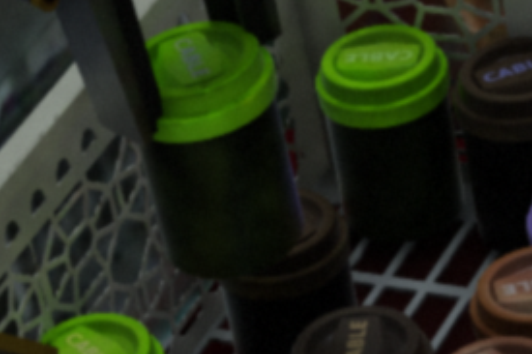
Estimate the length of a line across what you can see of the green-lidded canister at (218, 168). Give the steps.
Actual span ~ 8.5 cm
Opposite edges: (190, 23), (239, 276)
Span in the image = sqrt((239 - 190)**2 + (276 - 23)**2) = 258 px
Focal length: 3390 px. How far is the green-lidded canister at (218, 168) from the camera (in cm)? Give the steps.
Depth = focal length * actual span / span in the image = 3390 * 8.5 / 258 = 111.7 cm
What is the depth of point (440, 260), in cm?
131.7
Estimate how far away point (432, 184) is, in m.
1.31
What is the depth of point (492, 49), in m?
1.29
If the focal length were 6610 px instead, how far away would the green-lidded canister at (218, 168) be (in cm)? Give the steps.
Depth = focal length * actual span / span in the image = 6610 * 8.5 / 258 = 217.8 cm
